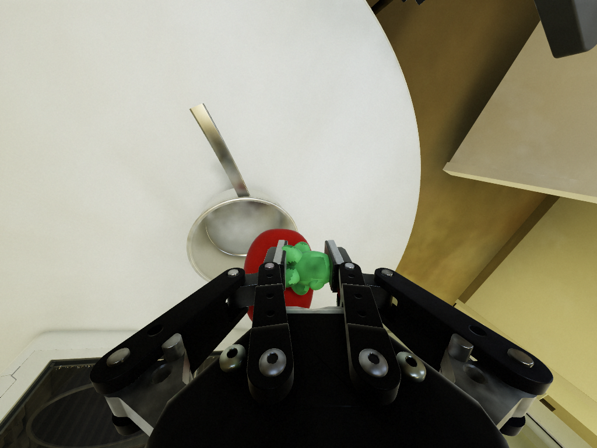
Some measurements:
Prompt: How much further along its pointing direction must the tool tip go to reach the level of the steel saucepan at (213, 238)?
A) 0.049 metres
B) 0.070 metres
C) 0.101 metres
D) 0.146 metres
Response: D

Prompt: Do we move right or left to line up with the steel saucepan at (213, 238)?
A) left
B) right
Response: A

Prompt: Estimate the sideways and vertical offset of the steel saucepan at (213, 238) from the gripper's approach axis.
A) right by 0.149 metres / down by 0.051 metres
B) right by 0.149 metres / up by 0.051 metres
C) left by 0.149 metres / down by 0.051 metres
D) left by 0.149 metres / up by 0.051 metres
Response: C

